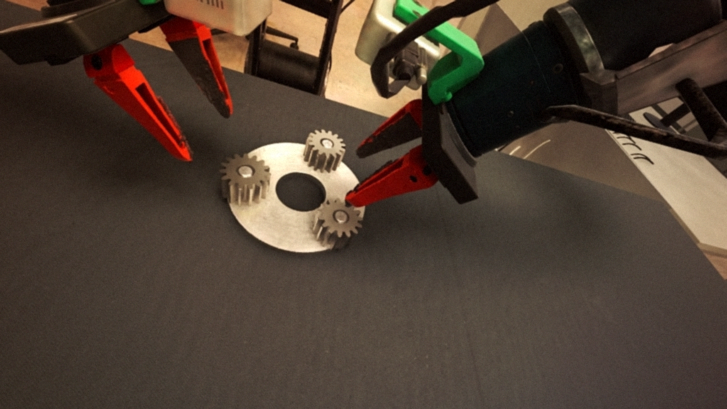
Q1. What's the distance to the surface at (182, 150) from the camera position? Roughly is fine.
A1. Approx. 20cm.

Q2. Of the two, the silver planetary gear at (334, 158) and the surface at (563, 10), which one is farther back?
A2. The silver planetary gear at (334, 158).

Q3. What distance separates the surface at (657, 158) from the camera? Roughly is fine.
A3. Approx. 120cm.

Q4. Based on this photo, what's the distance between the silver planetary gear at (334, 158) and the surface at (99, 301)? Roughly is fine.
A4. Approx. 21cm.

